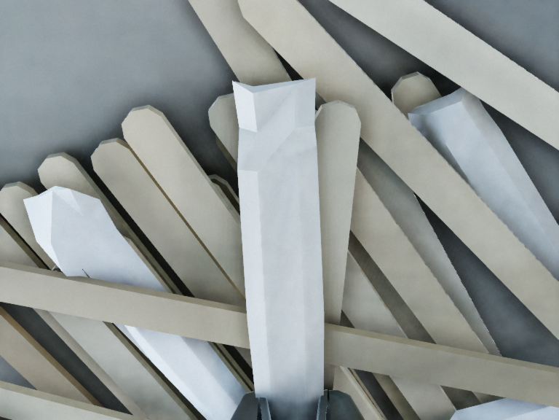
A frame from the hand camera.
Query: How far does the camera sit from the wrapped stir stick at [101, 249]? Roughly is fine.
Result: That's 9cm.
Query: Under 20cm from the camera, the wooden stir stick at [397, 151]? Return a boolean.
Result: true
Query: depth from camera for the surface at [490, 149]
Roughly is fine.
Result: Somewhere near 9cm.
